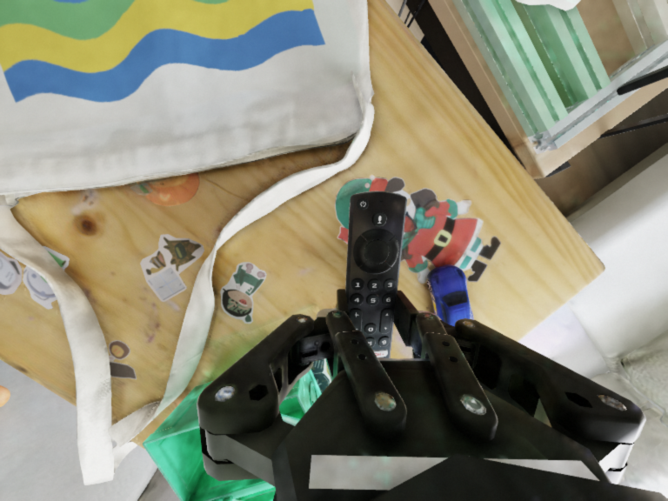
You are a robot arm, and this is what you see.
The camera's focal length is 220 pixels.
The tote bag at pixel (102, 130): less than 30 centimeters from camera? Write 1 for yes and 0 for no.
1

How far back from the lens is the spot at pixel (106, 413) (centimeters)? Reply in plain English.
It's about 22.9 centimeters away.

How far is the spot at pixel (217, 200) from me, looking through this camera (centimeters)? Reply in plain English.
About 19.8 centimeters.

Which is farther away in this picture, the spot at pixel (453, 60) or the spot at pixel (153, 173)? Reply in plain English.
The more distant is the spot at pixel (453, 60).

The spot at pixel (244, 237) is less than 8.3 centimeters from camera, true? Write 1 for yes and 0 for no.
0

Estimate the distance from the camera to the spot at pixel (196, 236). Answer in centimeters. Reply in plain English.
20.4 centimeters or so.

